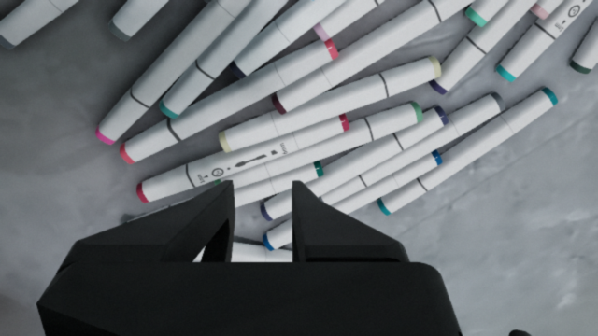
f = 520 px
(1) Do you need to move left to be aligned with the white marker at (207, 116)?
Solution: Yep.
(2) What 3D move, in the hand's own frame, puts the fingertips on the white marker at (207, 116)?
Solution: Left 0.045 m, down 0.039 m, forward 0.153 m.
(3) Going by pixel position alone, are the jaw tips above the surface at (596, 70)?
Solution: Nope.
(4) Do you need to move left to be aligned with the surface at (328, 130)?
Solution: Nope.
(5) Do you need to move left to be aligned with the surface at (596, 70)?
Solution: Nope.
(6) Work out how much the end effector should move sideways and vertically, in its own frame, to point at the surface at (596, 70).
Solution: Right 0.231 m, down 0.033 m.
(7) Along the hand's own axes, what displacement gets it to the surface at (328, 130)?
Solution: Right 0.032 m, down 0.057 m, forward 0.172 m.
